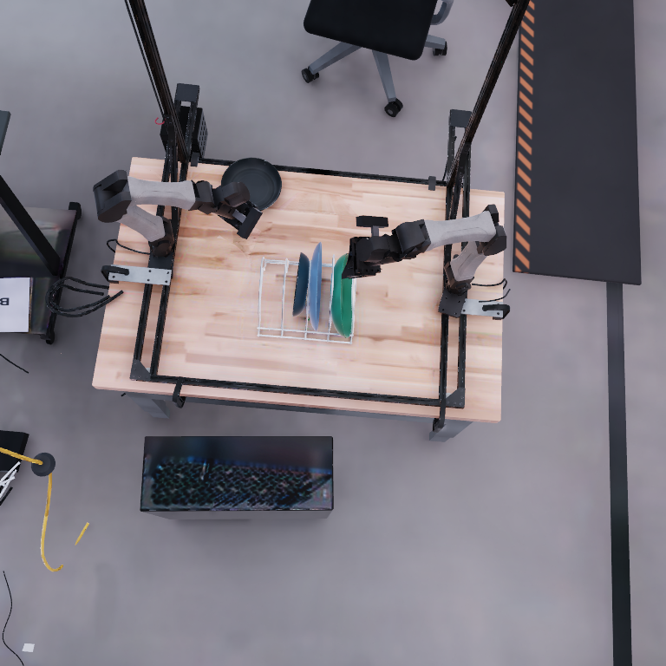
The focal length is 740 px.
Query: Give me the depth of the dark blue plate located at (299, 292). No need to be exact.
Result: Approximately 211 centimeters
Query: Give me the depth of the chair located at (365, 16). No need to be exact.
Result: Approximately 298 centimeters
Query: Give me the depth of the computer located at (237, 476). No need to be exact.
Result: Approximately 235 centimeters
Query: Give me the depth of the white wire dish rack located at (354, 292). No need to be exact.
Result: Approximately 210 centimeters
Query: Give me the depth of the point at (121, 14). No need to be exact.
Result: Approximately 351 centimeters
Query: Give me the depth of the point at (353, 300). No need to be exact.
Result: Approximately 208 centimeters
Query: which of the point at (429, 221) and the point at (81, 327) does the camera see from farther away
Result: The point at (81, 327)
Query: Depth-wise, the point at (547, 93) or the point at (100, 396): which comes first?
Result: The point at (100, 396)
